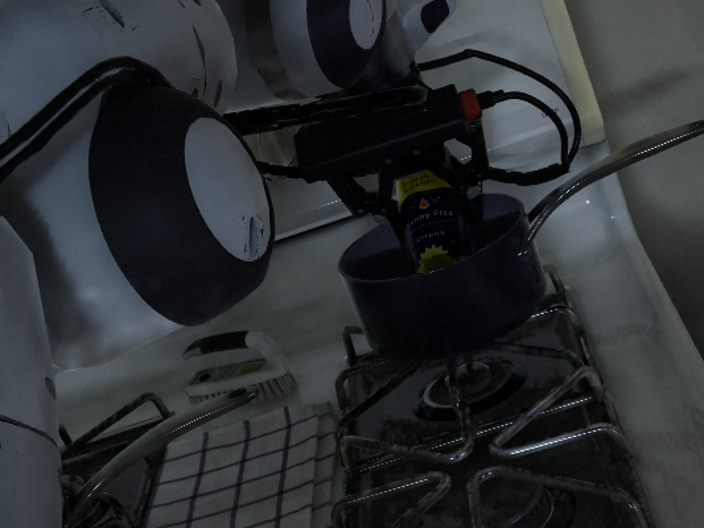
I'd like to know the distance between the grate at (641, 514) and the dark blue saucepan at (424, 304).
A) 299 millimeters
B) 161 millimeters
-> A)
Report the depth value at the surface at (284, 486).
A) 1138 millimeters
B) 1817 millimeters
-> A)
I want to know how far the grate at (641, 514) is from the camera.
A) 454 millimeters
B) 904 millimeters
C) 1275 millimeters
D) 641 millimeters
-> B)
